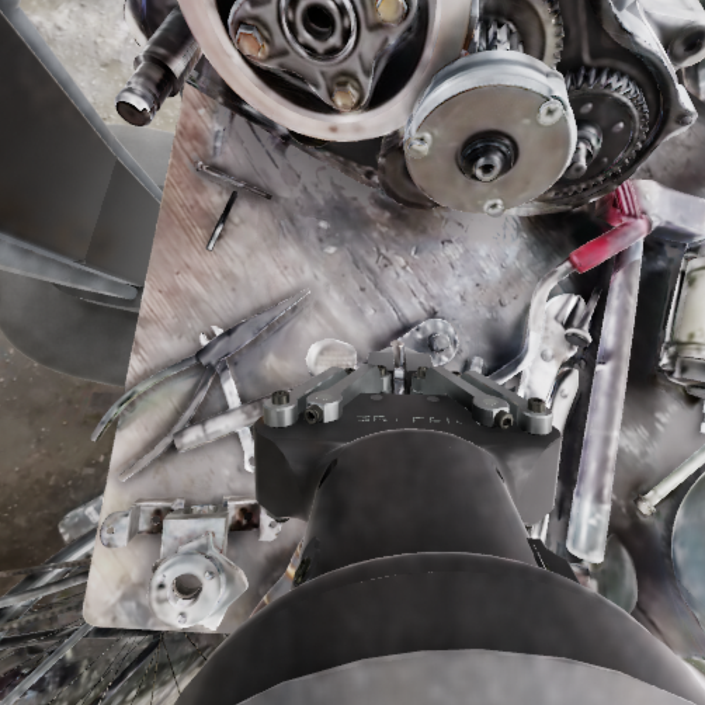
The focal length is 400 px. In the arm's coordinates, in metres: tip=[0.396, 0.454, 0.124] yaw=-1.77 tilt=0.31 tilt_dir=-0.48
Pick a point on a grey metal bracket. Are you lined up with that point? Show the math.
Grey metal bracket: pixel (127, 523)
Where the gripper would land: (380, 351)
Offset right in the image ≈ -0.176 m
Offset up in the image ≈ -0.124 m
Image right, in the arm's axes = (cos(yaw), sin(yaw)) = (cos(-1.77), sin(-1.77)) = (-0.198, -0.980)
Image up, in the arm's axes = (-sin(yaw), cos(yaw)) = (0.980, -0.198)
Move = offset right × image right + offset up × image up = -0.176 × (-0.198, -0.980) + (-0.124) × (0.980, -0.198) = (-0.087, 0.197) m
Target = tip + move = (0.396, 0.454) + (-0.087, 0.197) = (0.309, 0.651) m
Length of the move = √((-0.087)² + 0.197²) = 0.215 m
Lined up (within 0.02 m)? 0.215 ≥ 0.02, so no
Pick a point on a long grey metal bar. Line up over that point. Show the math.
Long grey metal bar: pixel (591, 465)
Where the gripper would land: (380, 351)
Offset right in the image ≈ 0.172 m
Offset up in the image ≈ -0.087 m
Image right, in the arm's axes = (cos(yaw), sin(yaw)) = (cos(-1.77), sin(-1.77)) = (-0.198, -0.980)
Image up, in the arm's axes = (-sin(yaw), cos(yaw)) = (0.980, -0.198)
Move = offset right × image right + offset up × image up = 0.172 × (-0.198, -0.980) + (-0.087) × (0.980, -0.198) = (-0.119, -0.151) m
Target = tip + move = (0.396, 0.454) + (-0.119, -0.151) = (0.277, 0.303) m
Length of the move = √((-0.119)² + (-0.151)²) = 0.192 m
Already lined up (within 0.02 m)? 0.192 ≥ 0.02, so no
